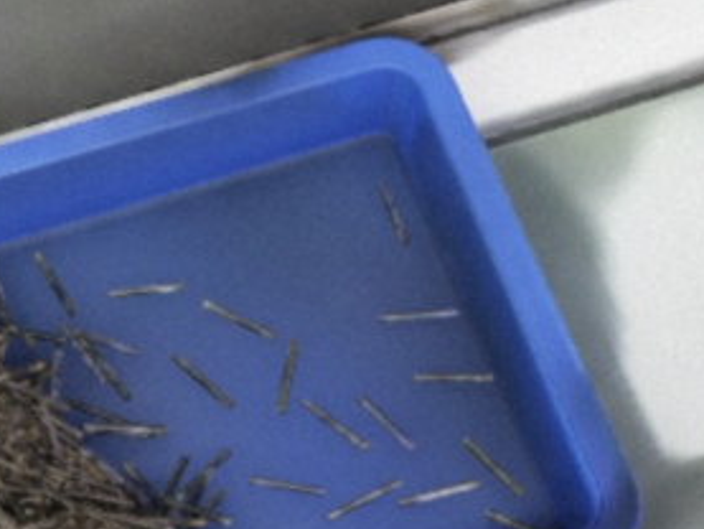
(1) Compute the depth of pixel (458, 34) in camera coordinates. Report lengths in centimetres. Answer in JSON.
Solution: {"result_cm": 76}
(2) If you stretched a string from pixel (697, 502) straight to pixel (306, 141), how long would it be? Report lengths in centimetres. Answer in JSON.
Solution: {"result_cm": 16}
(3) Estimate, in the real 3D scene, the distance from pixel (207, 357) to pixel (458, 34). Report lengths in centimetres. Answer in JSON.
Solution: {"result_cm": 14}
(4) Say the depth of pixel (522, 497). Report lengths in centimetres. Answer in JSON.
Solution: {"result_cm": 67}
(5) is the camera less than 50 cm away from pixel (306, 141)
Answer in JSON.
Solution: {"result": false}
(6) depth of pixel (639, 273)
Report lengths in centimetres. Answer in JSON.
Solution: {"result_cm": 71}
